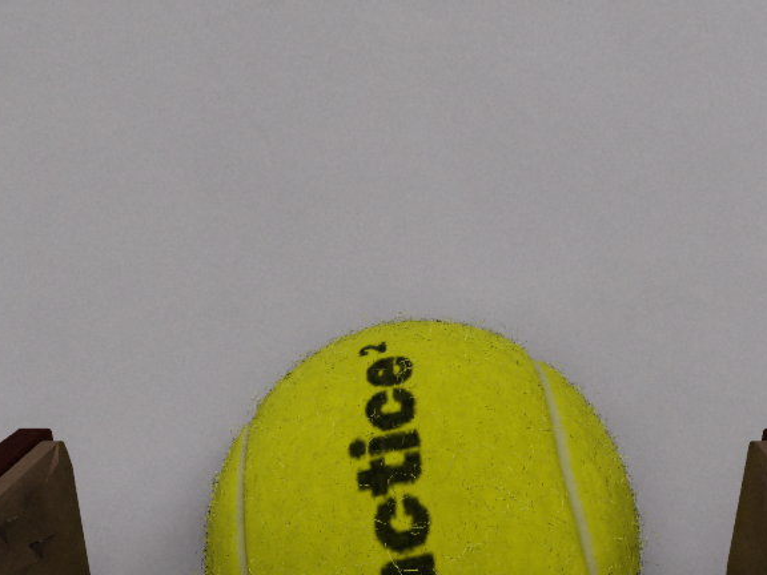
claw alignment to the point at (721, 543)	2.5 inches right, then 1.7 inches down
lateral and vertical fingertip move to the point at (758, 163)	4.1 inches right, then 1.1 inches up
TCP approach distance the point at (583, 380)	3.1 inches
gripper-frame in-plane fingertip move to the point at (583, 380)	1.6 inches right, then 0.7 inches down
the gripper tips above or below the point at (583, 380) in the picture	below
